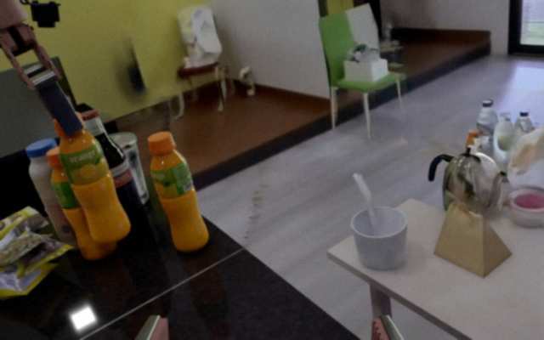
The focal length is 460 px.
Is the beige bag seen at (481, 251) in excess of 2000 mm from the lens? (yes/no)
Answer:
no
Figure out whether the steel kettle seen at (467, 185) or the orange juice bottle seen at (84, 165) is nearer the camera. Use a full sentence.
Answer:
Between the orange juice bottle seen at (84, 165) and the steel kettle seen at (467, 185), the lens is nearest to the orange juice bottle.
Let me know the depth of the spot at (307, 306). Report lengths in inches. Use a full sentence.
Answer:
The range from the camera to the spot at (307, 306) is 19.5 in.
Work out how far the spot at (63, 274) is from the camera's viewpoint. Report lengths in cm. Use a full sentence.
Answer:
Measured from the camera, the spot at (63, 274) is 63.8 cm away.
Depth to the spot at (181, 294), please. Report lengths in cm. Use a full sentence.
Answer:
Measured from the camera, the spot at (181, 294) is 55.3 cm away.
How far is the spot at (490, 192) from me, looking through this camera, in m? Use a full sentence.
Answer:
From the viewpoint of this photo, the spot at (490, 192) is 1.191 m away.
